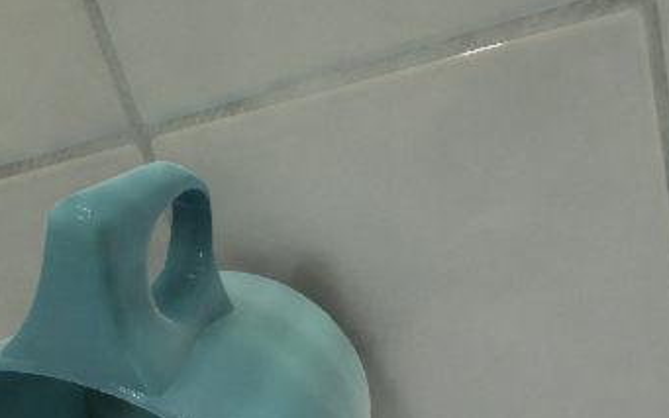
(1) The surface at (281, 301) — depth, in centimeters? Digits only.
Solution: 15.1
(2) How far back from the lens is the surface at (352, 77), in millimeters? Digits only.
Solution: 158
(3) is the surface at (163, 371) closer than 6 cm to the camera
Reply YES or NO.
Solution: NO
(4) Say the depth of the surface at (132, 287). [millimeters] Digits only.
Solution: 95
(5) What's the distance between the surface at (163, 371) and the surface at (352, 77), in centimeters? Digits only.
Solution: 8.3
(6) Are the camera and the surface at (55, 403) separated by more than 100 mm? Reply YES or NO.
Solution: YES
